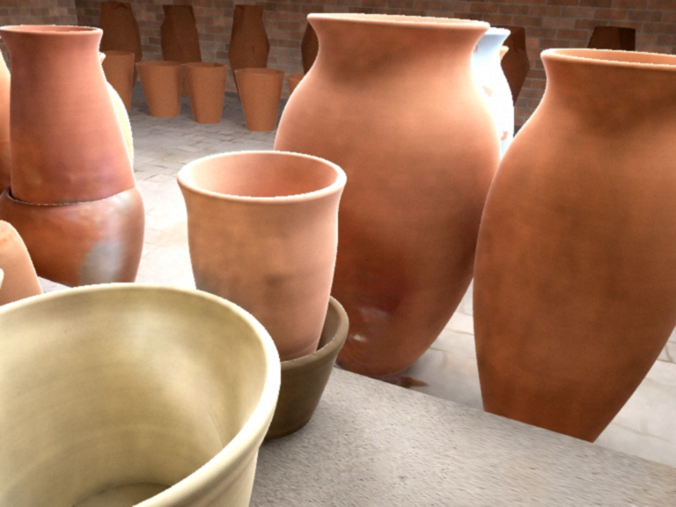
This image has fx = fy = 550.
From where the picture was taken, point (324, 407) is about 40 in away.
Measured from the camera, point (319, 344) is 39 in away.
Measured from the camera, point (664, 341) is 40 in away.
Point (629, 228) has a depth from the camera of 34 in.
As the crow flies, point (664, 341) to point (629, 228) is 11 in.
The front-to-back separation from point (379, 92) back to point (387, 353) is 11 in.
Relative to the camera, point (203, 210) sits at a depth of 30 in.
